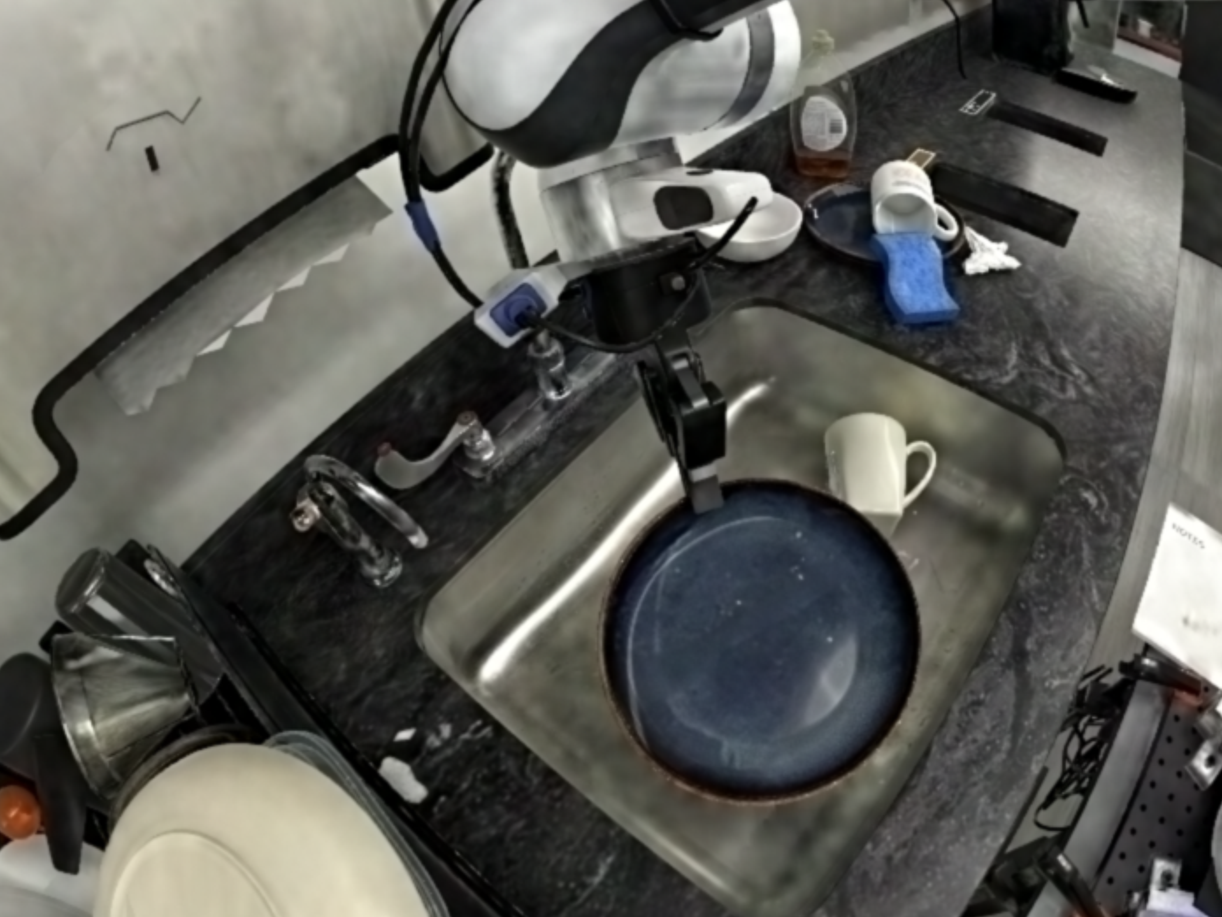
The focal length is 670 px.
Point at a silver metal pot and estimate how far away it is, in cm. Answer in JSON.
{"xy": [127, 726], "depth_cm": 29.8}
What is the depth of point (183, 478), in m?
0.47
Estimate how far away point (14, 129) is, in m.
0.14
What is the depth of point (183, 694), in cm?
33.9
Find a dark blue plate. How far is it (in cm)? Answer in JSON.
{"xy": [785, 668], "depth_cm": 42.9}
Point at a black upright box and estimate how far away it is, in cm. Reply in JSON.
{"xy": [1040, 25], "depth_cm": 101.7}
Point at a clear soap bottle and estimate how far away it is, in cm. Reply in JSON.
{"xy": [827, 113], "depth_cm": 76.9}
